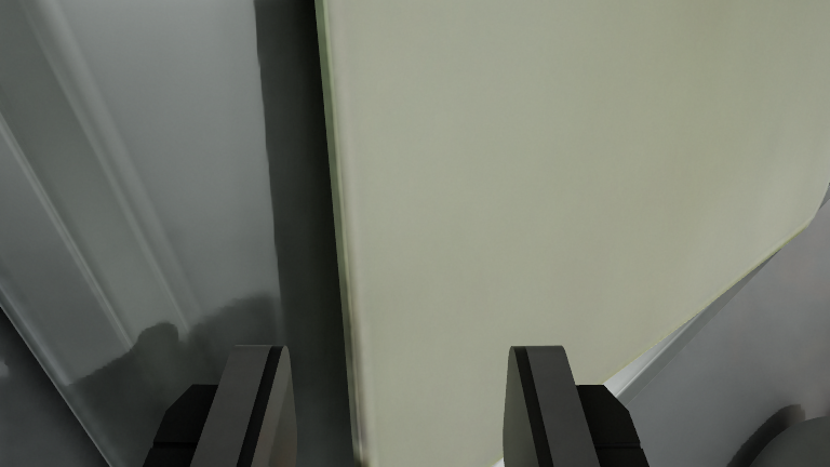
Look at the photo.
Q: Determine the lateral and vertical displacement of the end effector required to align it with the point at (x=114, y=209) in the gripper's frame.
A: Left: 38 mm / up: 26 mm.
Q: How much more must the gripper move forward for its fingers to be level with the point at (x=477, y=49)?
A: About 45 mm.
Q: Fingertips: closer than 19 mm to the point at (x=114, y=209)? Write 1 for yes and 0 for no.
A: 0
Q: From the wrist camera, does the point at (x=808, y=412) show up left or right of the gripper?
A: Right.
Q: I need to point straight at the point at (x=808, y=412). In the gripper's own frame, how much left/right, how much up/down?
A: Right: 230 mm / down: 241 mm.
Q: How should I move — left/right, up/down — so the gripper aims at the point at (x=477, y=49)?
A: Right: 12 mm / up: 38 mm.
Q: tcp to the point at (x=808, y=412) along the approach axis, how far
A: About 263 mm.
